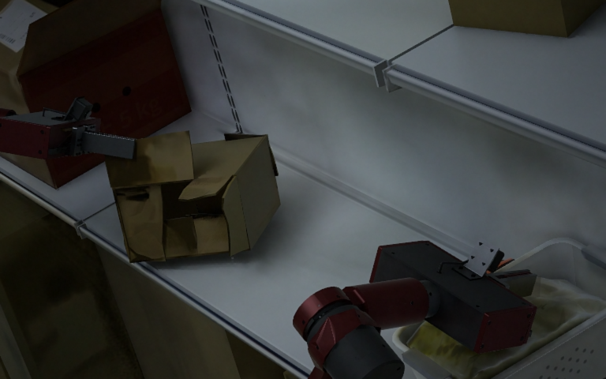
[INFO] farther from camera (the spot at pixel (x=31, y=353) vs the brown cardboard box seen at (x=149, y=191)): spot at pixel (x=31, y=353)
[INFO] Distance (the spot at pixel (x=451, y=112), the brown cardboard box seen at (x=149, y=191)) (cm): 43
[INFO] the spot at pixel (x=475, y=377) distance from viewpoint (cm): 171
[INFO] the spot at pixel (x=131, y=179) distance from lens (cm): 217
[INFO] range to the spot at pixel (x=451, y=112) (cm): 198
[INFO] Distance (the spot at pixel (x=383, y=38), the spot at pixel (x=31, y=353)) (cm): 144
